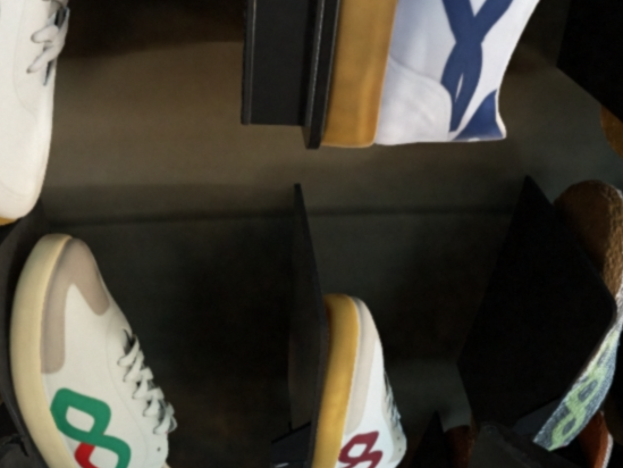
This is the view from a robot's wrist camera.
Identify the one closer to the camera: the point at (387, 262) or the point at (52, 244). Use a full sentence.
In this photo, of the point at (387, 262) and the point at (52, 244), the one closer to the camera is the point at (52, 244).
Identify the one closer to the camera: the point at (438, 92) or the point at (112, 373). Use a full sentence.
In this photo, of the point at (438, 92) and the point at (112, 373), the one closer to the camera is the point at (438, 92).
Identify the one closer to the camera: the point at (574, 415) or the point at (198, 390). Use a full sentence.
In this photo, of the point at (574, 415) and the point at (198, 390), the one closer to the camera is the point at (574, 415).
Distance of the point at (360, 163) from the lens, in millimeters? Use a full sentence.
The point at (360, 163) lies at roughly 327 mm from the camera.
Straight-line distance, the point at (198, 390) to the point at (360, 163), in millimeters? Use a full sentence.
The point at (360, 163) lies at a distance from the point at (198, 390) of about 276 mm.
